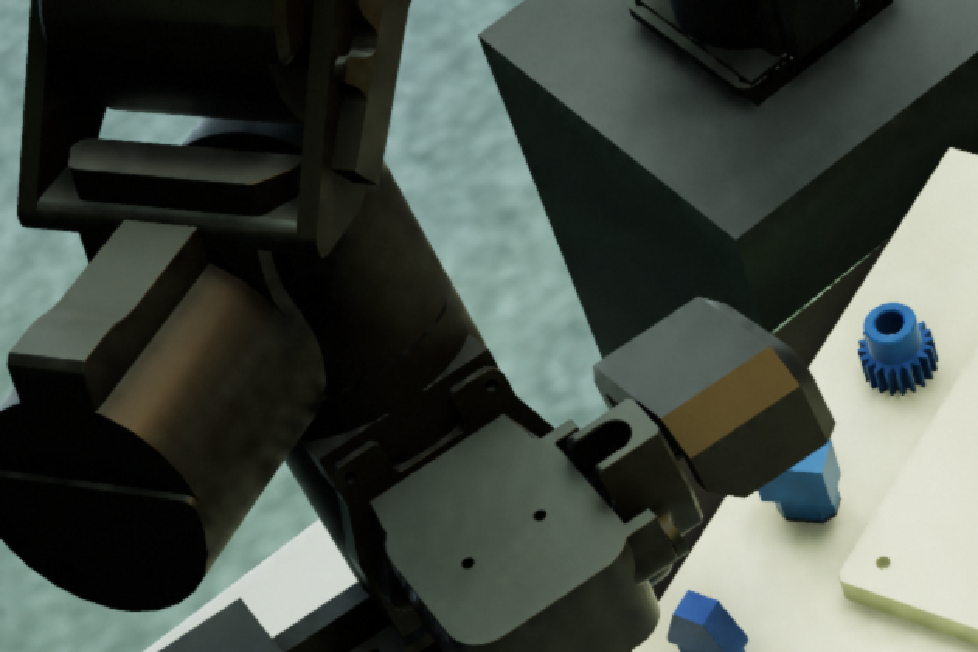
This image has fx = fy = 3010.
Hey, how wide's the blue toothed cylinder at (894, 332)? [cm] Leave out the unit.
2.2

How far do you reckon the blue toothed cylinder at (894, 332) is from the small blue block at (694, 629)? [cm] Leave out the unit.
11.9

